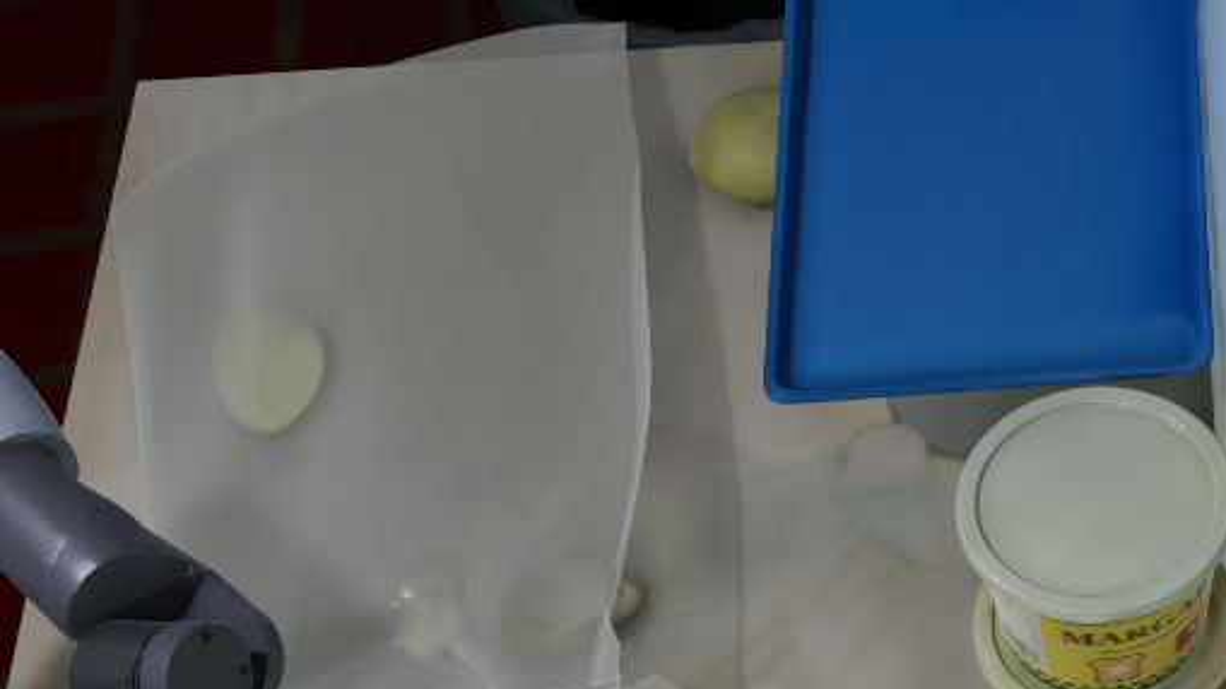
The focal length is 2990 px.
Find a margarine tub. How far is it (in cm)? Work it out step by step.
Pixel: (1073, 589)
Edges: (1041, 688), (1132, 390)
Apparent size = √((1132 - 1041)² + (688 - 390)²) = 312 px
Real size ≈ 16.1 cm
Distance = focal length × real size / apparent size = 2990 × 16.1 / 312 = 154.3 cm
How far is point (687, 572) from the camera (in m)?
1.894
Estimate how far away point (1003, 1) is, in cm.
190.8
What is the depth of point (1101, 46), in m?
1.873
